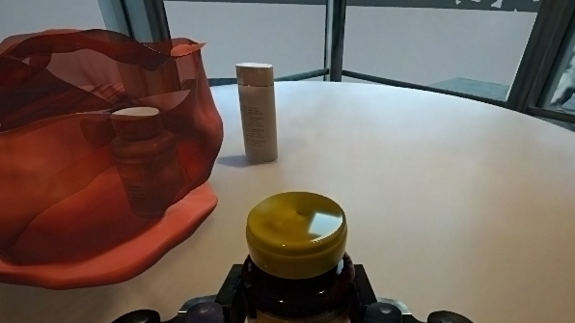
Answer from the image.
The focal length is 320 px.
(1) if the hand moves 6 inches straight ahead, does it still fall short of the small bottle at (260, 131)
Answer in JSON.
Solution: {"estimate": true}
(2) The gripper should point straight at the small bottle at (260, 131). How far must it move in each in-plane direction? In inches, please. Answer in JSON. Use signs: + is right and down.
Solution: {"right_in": -2.2, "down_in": -2.9}
